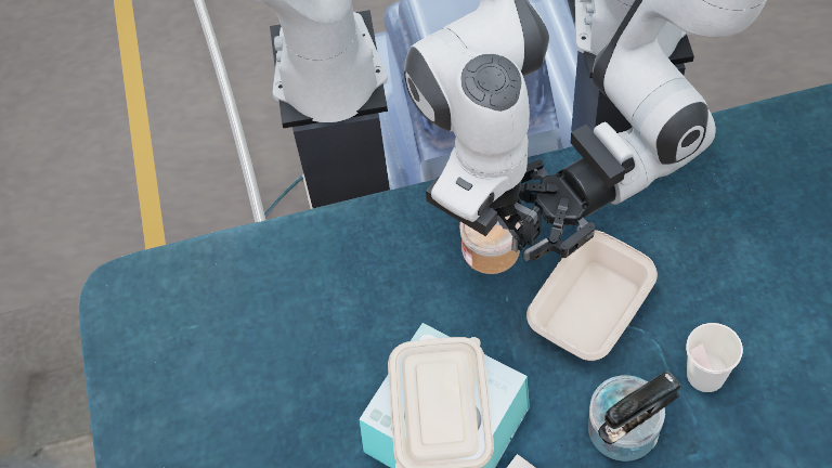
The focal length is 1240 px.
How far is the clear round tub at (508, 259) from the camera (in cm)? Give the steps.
True size ≈ 7.1 cm
Opposite edges: (463, 254), (513, 264)
Size in pixels = √((513 - 463)² + (264 - 254)²) = 51 px
Depth = focal length × true size / size in pixels = 1240 × 7.1 / 51 = 172.6 cm
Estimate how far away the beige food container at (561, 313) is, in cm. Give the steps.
True size ≈ 13.2 cm
Opposite edges: (554, 269), (631, 320)
Size in pixels = √((631 - 554)² + (320 - 269)²) = 92 px
Depth = focal length × true size / size in pixels = 1240 × 13.2 / 92 = 177.9 cm
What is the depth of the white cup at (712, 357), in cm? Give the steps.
True size ≈ 7.2 cm
Opposite edges: (688, 357), (740, 357)
Size in pixels = 740 - 688 = 52 px
Depth = focal length × true size / size in pixels = 1240 × 7.2 / 52 = 171.7 cm
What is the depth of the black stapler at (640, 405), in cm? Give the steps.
True size ≈ 12.3 cm
Opposite edges: (599, 434), (677, 380)
Size in pixels = √((677 - 599)² + (434 - 380)²) = 95 px
Depth = focal length × true size / size in pixels = 1240 × 12.3 / 95 = 160.5 cm
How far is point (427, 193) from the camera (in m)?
1.53
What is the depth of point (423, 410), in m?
1.61
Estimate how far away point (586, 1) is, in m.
2.01
